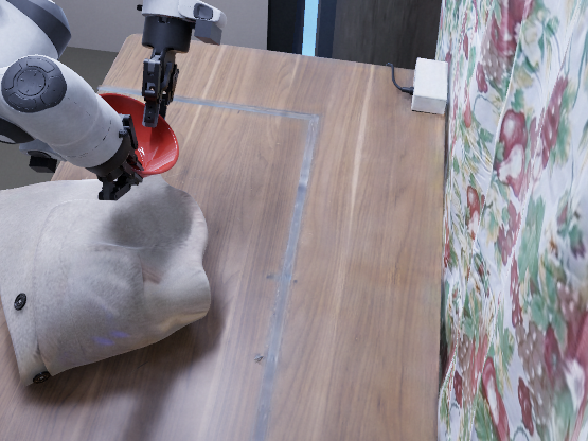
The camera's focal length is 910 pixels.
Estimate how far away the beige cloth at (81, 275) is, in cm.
140.0
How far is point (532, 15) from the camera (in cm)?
92.7
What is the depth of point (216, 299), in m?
1.51
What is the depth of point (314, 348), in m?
1.46
